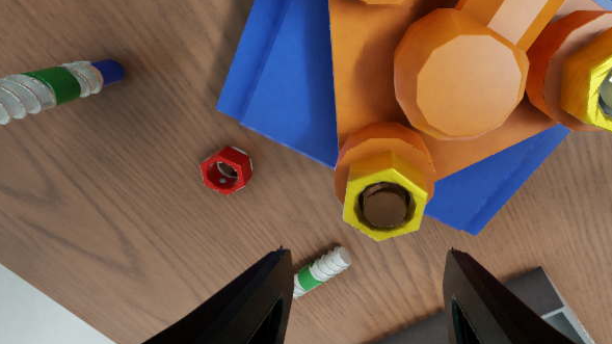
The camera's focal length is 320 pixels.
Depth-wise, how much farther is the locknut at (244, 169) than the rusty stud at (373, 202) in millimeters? 135 millimetres.
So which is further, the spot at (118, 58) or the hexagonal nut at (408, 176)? The spot at (118, 58).
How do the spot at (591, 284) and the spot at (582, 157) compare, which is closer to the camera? The spot at (582, 157).
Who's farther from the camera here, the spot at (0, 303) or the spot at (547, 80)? The spot at (0, 303).
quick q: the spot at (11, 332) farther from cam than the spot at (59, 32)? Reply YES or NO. YES.
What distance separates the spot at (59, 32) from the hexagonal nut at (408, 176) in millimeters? 251 millimetres.
